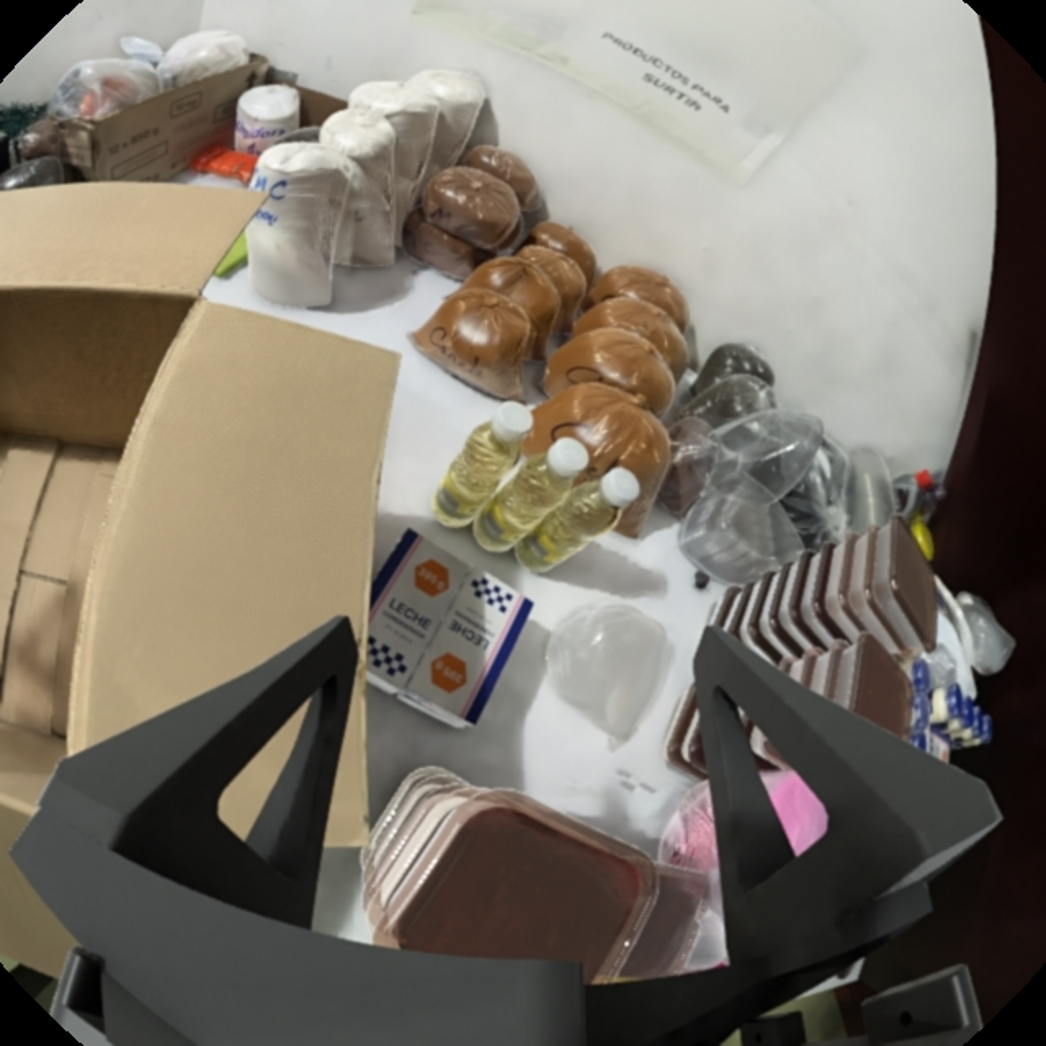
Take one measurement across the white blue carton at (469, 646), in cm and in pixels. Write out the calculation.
True size ≈ 6.2 cm
Opposite edges: (436, 628), (504, 665)
Size in pixels = √((504 - 436)² + (665 - 628)²) = 77 px
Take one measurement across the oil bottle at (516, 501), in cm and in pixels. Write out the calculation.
True size ≈ 4.7 cm
Opposite edges: (501, 487), (539, 524)
Size in pixels = √((539 - 501)² + (524 - 487)²) = 53 px
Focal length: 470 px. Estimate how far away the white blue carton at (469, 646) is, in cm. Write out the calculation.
Depth = focal length × true size / size in pixels = 470 × 6.2 / 77 = 37.8 cm
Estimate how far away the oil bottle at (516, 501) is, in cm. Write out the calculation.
Depth = focal length × true size / size in pixels = 470 × 4.7 / 53 = 41.7 cm
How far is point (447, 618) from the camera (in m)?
0.360
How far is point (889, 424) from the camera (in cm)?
67.9
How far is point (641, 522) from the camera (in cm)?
54.8
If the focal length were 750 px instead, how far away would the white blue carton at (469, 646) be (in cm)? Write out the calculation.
Depth = focal length × true size / size in pixels = 750 × 6.2 / 77 = 60.4 cm
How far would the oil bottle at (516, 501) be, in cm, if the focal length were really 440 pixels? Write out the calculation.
Depth = focal length × true size / size in pixels = 440 × 4.7 / 53 = 39.0 cm
